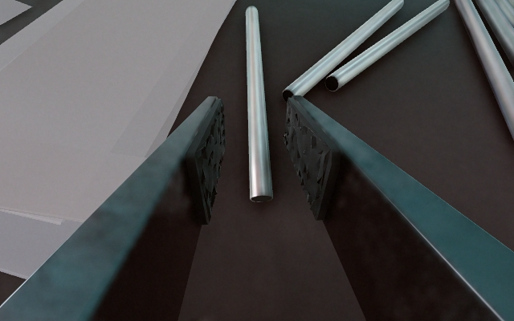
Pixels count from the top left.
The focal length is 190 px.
Operator: Out of the flat panel seen at (x=10, y=51) and the silver rod seen at (x=254, y=135), which is closer to the end effector?
Robot: the silver rod
Operator: How far is the silver metal rod seen at (x=501, y=76) in front of your fingers, counting only the gripper's forward direction?
Robot: 5 centimetres
Operator: Relative to the gripper, how far over to the left or right is point (x=477, y=16)?
Robot: right: 21 centimetres
Operator: Out of point (x=507, y=56) and point (x=471, y=83), which is closer to the end effector?
Robot: point (x=471, y=83)
Operator: how far forward must the claw go to be level with point (x=477, y=16)
Robot: 12 centimetres
Operator: Based on the wrist camera image, which vertical direction must the end effector shift to point directly at the silver metal rod seen at (x=501, y=76)?
Robot: up
